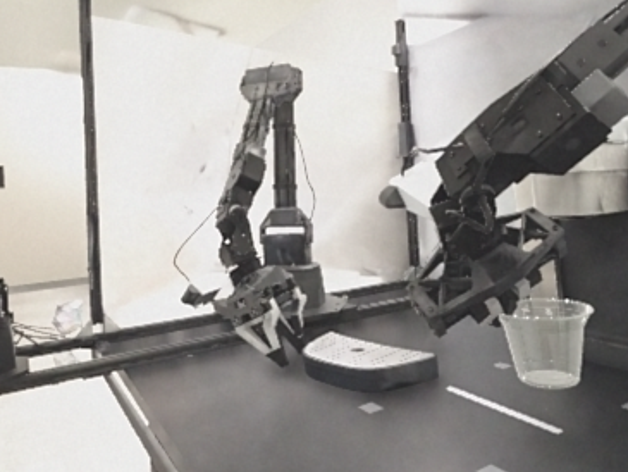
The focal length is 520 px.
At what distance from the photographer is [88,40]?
892mm

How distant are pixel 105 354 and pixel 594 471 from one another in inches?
28.97

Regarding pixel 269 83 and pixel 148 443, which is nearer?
pixel 148 443

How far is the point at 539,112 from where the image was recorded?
34.8cm

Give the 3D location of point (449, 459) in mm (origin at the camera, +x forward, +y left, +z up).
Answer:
(496, -121, -194)

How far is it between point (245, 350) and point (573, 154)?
2.072 ft

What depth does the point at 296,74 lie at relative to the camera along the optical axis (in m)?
0.928

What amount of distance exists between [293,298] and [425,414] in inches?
11.29

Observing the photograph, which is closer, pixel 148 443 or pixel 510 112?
pixel 510 112

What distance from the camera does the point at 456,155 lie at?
1.315 feet

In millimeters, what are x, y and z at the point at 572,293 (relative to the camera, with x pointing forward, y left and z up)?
(741, -354, -73)

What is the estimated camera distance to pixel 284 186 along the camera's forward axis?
964mm

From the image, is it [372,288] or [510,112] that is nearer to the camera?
[510,112]

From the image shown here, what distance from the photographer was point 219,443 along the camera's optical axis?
1.803 feet

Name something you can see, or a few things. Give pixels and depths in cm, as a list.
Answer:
- clear plastic cup [551, 362]: 53.5 cm
- perforated drip tray [341, 379]: 66.8 cm

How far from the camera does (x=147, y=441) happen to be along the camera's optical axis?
0.576 m

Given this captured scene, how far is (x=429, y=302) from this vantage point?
483mm

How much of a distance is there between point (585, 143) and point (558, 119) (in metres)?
0.028
